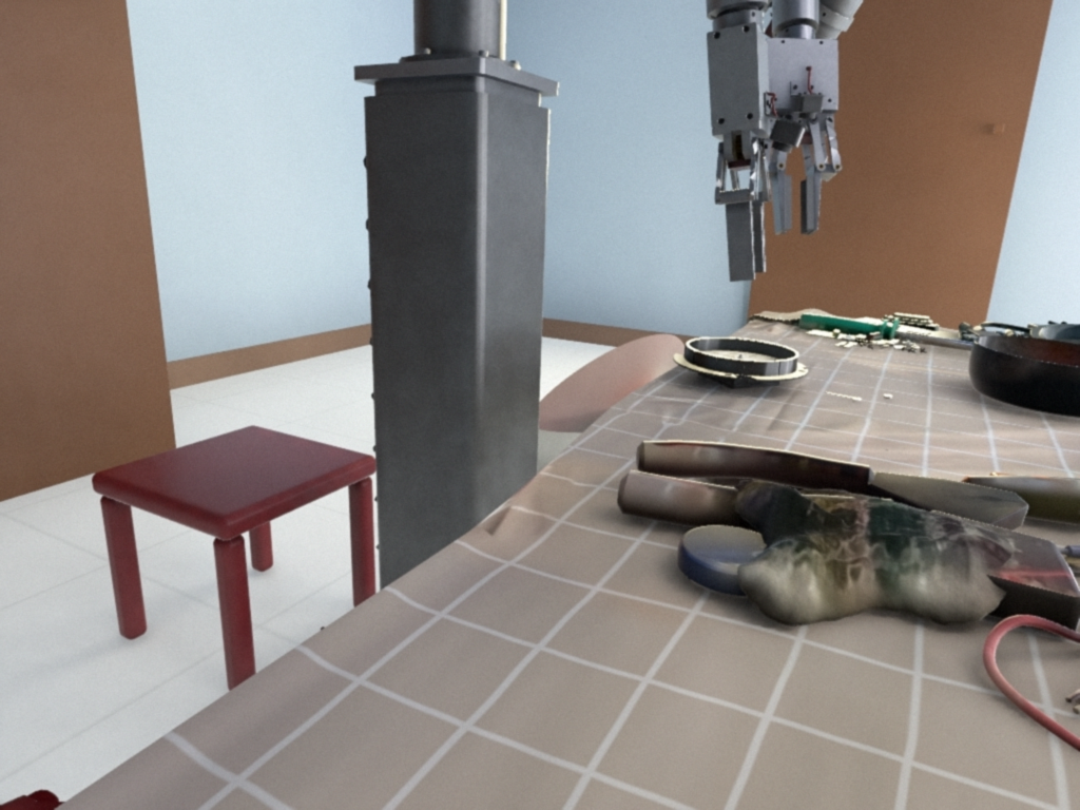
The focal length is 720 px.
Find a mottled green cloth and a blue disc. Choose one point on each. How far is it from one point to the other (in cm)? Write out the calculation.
Mottled green cloth: pixel (857, 541), depth ≈ 32.9 cm
Blue disc: pixel (717, 567), depth ≈ 31.2 cm
Offset across the image ≈ 6.9 cm
Depth offset = 32.9 - 31.2 = 1.7 cm
Straight-line distance = √(offset across the image² + depth offset²) = √(6.9² + 1.7²) = 7.1 cm
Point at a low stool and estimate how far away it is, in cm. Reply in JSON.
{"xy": [246, 466], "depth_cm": 111.1}
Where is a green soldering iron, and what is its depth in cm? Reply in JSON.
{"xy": [870, 328], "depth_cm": 91.5}
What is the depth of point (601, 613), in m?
0.299
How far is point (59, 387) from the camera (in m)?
1.682
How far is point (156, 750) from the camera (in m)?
0.214
